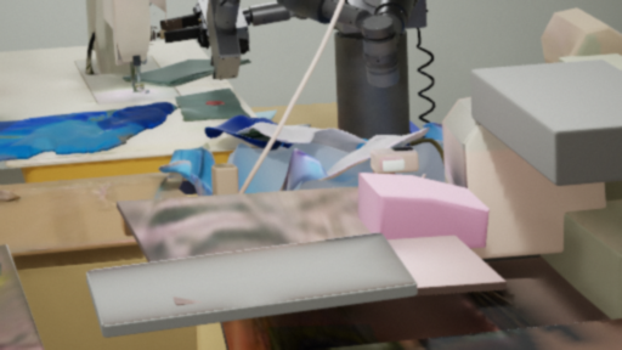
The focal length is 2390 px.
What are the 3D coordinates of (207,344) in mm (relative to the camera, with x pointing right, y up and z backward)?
(-175, -286, -4040)

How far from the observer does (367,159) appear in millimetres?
4286

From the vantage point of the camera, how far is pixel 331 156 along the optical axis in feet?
14.727

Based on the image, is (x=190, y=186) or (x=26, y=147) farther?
(x=190, y=186)

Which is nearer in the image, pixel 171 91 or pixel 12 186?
pixel 12 186

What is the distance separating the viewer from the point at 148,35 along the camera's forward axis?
198.66 inches

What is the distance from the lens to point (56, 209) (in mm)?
4255

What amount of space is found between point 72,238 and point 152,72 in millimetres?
1337

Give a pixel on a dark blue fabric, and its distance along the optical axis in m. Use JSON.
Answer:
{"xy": [243, 124], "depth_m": 4.635}

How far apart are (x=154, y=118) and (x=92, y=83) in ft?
1.566

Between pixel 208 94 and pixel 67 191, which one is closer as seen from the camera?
pixel 67 191

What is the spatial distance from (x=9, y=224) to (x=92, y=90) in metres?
1.065

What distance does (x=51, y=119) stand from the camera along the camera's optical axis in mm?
4816

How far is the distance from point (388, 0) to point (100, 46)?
1.027m

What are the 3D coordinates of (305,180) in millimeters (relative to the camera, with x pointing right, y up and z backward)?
(-10, -10, -4300)

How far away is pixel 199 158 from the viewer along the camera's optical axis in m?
4.547

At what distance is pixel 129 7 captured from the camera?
502.4 centimetres

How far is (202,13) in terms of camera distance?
5145 millimetres

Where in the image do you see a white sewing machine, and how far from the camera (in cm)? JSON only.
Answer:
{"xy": [120, 38], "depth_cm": 503.6}
